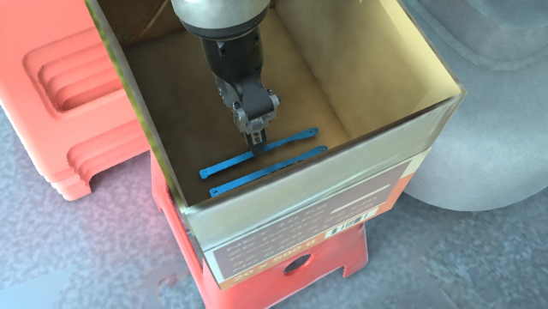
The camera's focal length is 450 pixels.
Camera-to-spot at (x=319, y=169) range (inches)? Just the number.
11.2
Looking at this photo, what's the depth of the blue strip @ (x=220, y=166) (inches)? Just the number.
19.0
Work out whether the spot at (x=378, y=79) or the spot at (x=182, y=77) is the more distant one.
spot at (x=182, y=77)
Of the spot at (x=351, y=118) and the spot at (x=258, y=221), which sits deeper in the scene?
spot at (x=351, y=118)
